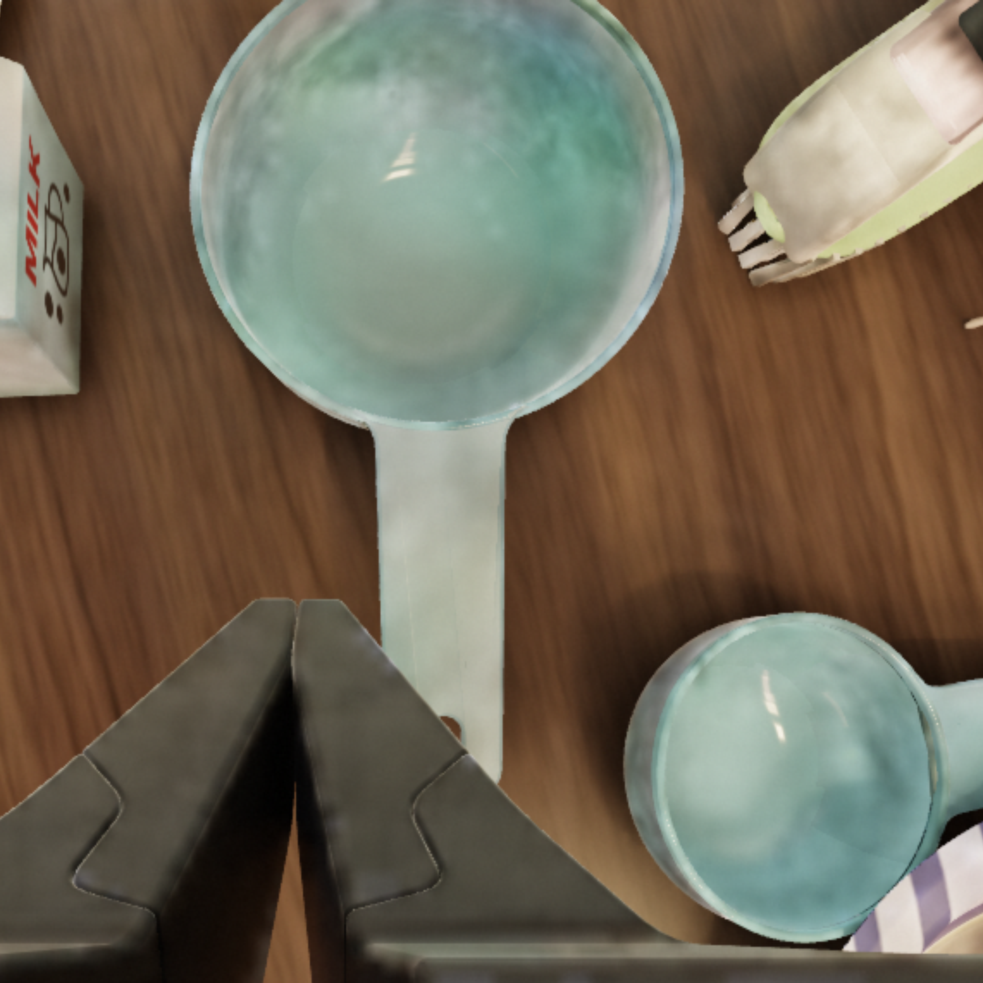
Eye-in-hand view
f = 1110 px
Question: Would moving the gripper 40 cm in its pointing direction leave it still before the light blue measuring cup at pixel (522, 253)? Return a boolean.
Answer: False

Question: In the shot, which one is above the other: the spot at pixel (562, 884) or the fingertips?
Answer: The fingertips

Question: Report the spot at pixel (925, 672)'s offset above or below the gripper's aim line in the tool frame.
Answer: Down by 7.7 cm

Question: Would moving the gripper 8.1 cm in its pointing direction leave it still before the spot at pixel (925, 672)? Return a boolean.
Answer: True

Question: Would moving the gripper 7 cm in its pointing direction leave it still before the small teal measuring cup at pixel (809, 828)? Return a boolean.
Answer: True

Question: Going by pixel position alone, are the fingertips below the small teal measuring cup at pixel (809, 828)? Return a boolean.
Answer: False

